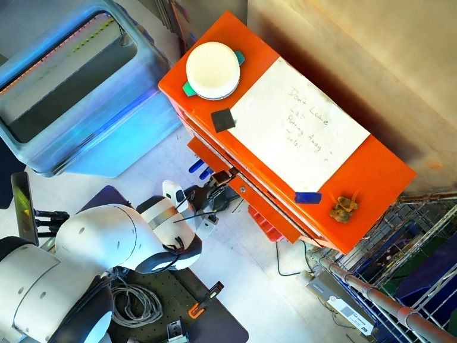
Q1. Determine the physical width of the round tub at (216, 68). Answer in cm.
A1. approximately 12.3 centimetres

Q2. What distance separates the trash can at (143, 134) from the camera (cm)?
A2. approximately 169.9 centimetres

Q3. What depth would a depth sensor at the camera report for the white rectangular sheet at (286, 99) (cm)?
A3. approximately 101.1 centimetres

